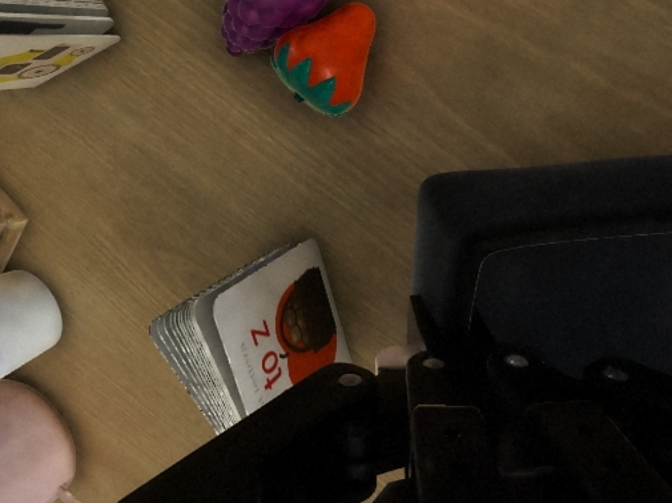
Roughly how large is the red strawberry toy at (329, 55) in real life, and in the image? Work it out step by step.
Real span ≈ 4.1 cm
Opposite edges: (314, 21), (353, 106)
Span in the image = √((353 − 314)² + (106 − 21)²) = 94 px
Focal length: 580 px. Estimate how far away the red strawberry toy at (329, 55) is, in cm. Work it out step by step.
Distance = focal length × real span ÷ span in the image = 580 × 4.1 ÷ 94 = 25.3 cm
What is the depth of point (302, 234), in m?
0.334
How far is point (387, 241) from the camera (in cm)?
31.3
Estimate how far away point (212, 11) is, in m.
0.312
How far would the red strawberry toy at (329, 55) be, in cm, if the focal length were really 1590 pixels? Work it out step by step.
Distance = focal length × real span ÷ span in the image = 1590 × 4.1 ÷ 94 = 69.4 cm
